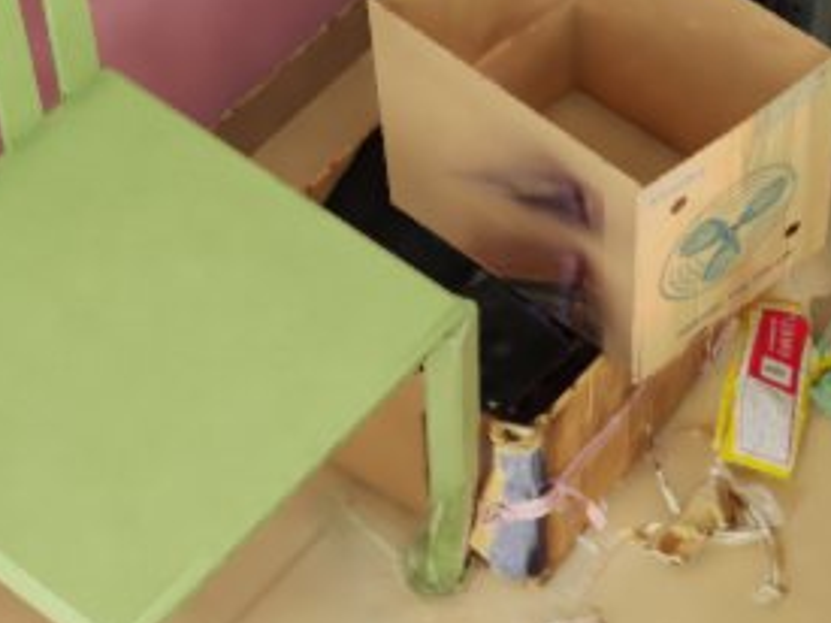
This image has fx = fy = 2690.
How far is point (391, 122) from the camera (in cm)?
243.7
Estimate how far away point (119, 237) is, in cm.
222.6
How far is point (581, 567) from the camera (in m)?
2.58
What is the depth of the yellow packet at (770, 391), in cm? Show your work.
Real size ≈ 7.3 cm
Edge pixels: (734, 384), (806, 399)
Size in pixels = sqrt((806 - 734)^2 + (399 - 384)^2) = 74 px
Distance = focal length * real size / size in pixels = 2690 * 7.3 / 74 = 265.4 cm
